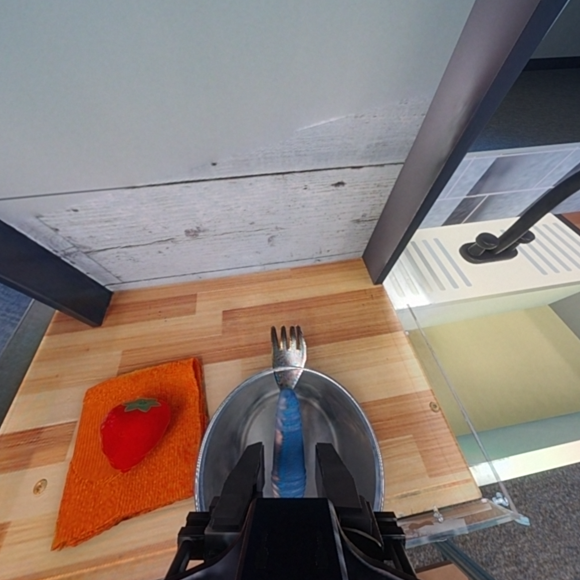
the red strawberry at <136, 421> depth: 13.2cm
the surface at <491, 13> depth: 9.8cm
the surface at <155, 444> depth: 14.1cm
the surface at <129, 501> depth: 13.5cm
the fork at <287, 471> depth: 12.4cm
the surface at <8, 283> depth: 15.5cm
